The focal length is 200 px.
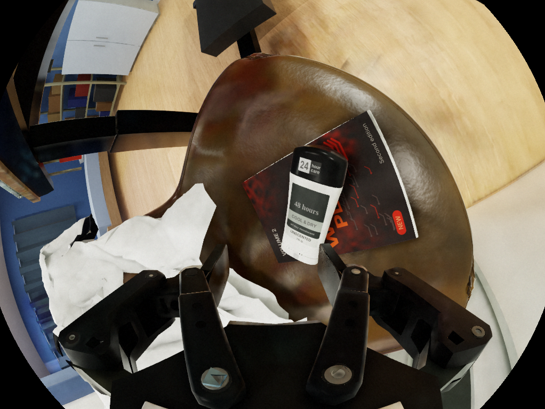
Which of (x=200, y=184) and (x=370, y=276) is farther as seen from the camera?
(x=200, y=184)

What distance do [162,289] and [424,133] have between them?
0.902 ft

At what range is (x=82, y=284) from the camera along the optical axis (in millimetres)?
240

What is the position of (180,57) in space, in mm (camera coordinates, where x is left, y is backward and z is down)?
(658, -1061, -1047)

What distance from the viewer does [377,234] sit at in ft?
0.665

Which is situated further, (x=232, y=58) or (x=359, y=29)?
(x=232, y=58)

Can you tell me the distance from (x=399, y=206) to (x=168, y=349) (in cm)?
40.5

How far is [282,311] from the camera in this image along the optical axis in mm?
272

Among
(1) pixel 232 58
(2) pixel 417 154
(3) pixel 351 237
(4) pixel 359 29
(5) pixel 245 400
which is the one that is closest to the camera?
(5) pixel 245 400

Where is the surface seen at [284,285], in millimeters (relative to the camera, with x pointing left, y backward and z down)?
(-22, -346, 148)

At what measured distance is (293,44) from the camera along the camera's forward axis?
634 millimetres

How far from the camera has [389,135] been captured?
0.620ft

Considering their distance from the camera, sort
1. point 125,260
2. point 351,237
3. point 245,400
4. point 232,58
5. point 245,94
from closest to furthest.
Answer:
point 245,400
point 351,237
point 245,94
point 125,260
point 232,58

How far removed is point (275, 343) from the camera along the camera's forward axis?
1.86 inches

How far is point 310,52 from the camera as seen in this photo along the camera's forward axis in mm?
610

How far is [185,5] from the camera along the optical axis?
95.3cm

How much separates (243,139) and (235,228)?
0.179m

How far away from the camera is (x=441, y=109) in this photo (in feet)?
1.361

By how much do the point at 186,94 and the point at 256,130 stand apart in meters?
1.131

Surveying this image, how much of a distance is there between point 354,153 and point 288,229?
121mm

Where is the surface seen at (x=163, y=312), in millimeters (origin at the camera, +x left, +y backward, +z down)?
(50, -73, 50)

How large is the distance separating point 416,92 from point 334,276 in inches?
26.72

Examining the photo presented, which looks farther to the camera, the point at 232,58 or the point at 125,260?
the point at 232,58
